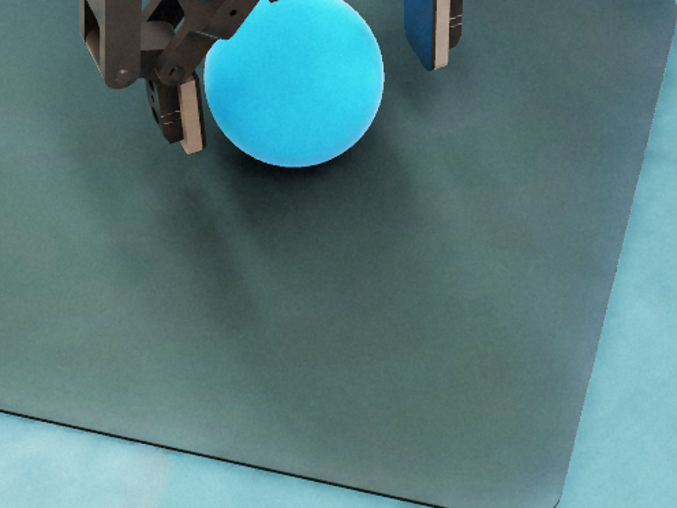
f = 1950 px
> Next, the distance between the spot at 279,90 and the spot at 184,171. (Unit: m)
Around 0.061 m.
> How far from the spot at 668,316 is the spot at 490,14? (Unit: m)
Around 0.152 m.
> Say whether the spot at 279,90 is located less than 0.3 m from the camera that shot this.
No.
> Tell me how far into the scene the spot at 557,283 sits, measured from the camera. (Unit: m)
Around 0.667 m.
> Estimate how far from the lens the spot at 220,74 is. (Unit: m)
Around 0.669 m.
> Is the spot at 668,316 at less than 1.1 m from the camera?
Yes.
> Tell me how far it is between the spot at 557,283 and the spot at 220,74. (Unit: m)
Around 0.136 m.
